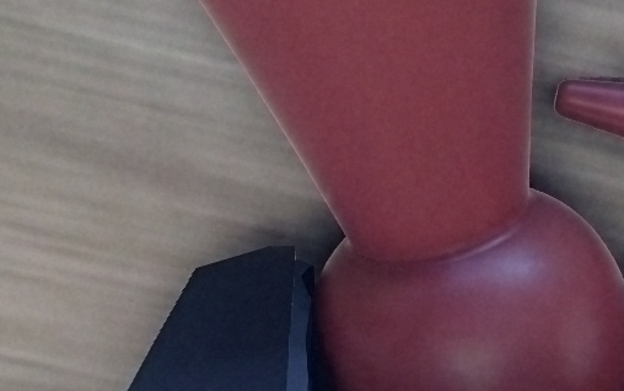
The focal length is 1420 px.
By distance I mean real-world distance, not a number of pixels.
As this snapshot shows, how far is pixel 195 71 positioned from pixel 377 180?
0.034 metres

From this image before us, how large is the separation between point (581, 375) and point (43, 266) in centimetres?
6.1

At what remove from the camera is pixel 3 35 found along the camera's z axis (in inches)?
5.64

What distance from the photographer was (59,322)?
6.03 inches

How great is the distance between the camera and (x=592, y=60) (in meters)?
0.144

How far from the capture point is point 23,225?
0.491 feet

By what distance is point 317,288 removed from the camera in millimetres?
129

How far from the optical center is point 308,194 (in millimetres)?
148

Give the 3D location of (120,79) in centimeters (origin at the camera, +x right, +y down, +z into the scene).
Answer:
(-1.9, -1.2, 14.5)

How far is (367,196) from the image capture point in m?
0.118

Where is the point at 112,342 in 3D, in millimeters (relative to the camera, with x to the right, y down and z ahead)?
(-21, 16, 154)

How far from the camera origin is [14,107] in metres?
0.146

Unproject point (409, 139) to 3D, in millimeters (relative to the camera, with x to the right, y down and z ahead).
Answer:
(8, -4, 114)

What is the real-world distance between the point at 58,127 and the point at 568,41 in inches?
2.07

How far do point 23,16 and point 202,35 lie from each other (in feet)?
0.058

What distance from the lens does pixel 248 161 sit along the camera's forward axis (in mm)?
147
